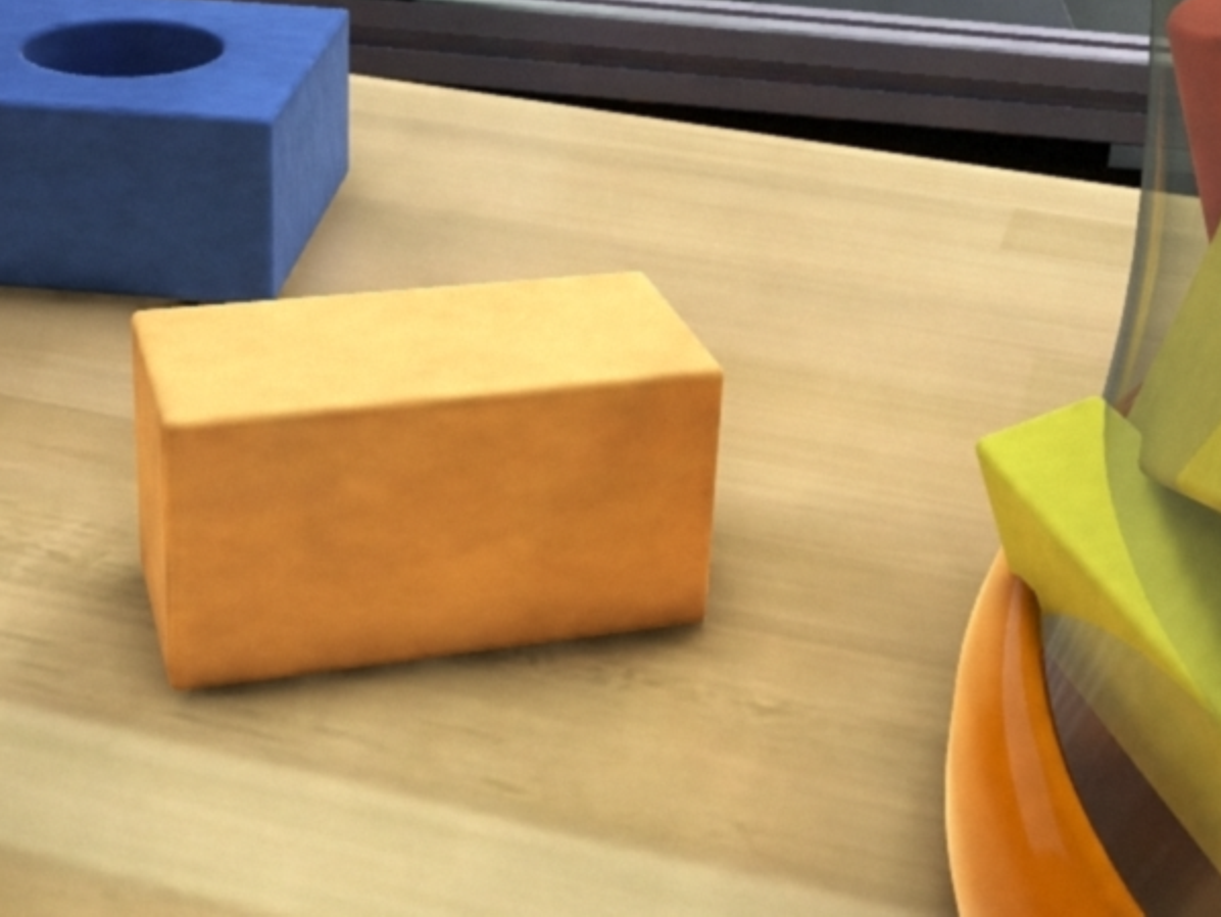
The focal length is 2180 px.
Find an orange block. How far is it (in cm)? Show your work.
Pixel: (546, 497)
Edges: (138, 501), (716, 456)
Size in pixels = √((716 - 138)² + (501 - 456)²) = 580 px
Actual size ≈ 7.7 cm
Depth = focal length × actual size / size in pixels = 2180 × 7.7 / 580 = 28.9 cm
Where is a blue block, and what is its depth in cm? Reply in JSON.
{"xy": [150, 139], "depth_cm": 38.9}
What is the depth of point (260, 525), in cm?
28.0
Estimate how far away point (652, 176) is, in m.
0.479
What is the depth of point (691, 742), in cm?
28.3
